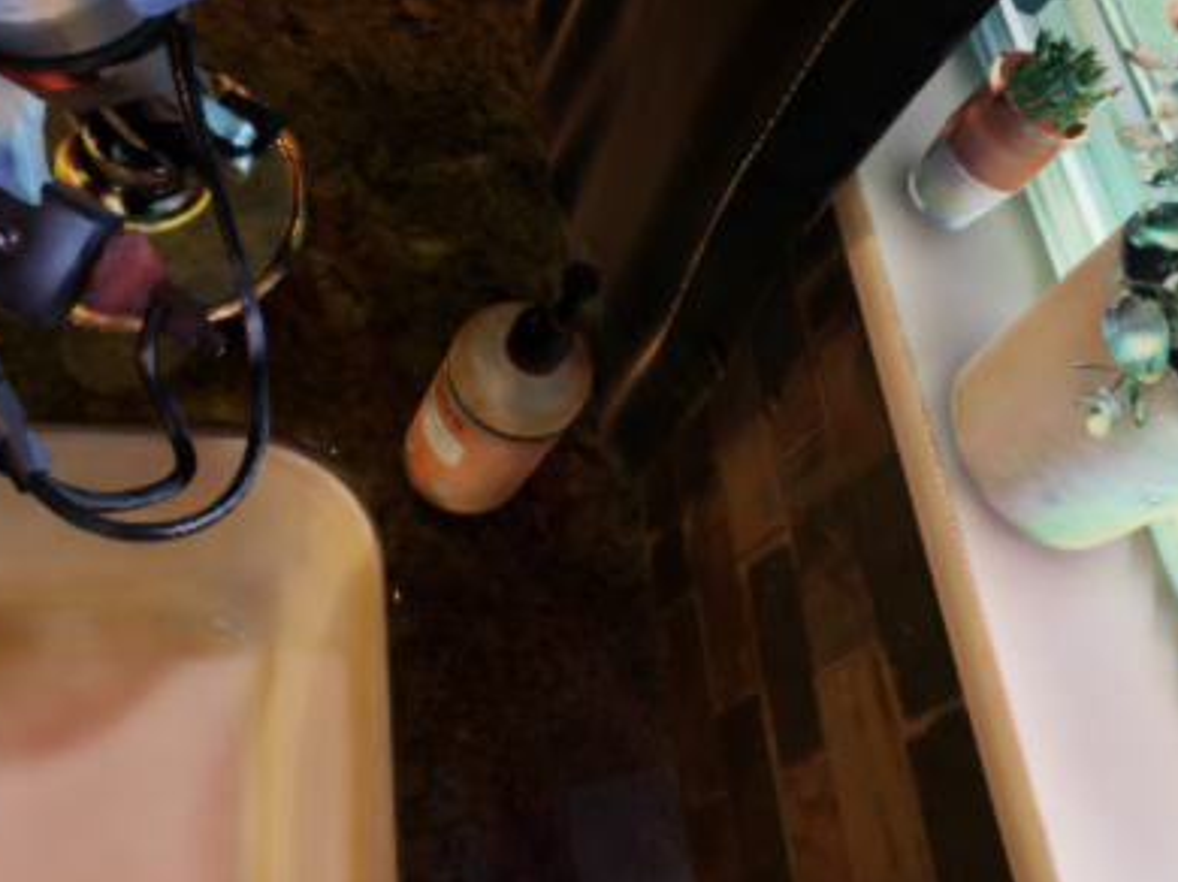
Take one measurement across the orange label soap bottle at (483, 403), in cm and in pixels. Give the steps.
True span ≈ 6.5 cm
Edges: (435, 375), (552, 445)
Span in pixels = √((552 − 435)² + (445 − 375)²) = 136 px
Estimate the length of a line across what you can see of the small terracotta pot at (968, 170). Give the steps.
True span ≈ 8.0 cm
Edges: (939, 223), (1071, 60)
Span in pixels = √((1071 − 939)² + (223 − 60)²) = 210 px
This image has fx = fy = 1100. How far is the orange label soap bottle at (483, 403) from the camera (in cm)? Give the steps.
Depth = focal length × true span ÷ span in pixels = 1100 × 6.5 ÷ 136 = 52.6 cm
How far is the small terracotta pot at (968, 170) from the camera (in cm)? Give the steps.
Depth = focal length × true span ÷ span in pixels = 1100 × 8.0 ÷ 210 = 41.9 cm
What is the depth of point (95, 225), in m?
0.321
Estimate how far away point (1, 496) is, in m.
0.552
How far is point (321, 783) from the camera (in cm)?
58.1
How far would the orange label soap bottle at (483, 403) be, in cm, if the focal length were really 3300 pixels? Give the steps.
Depth = focal length × true span ÷ span in pixels = 3300 × 6.5 ÷ 136 = 157.7 cm
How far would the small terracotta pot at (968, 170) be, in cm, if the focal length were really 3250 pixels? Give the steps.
Depth = focal length × true span ÷ span in pixels = 3250 × 8.0 ÷ 210 = 123.8 cm
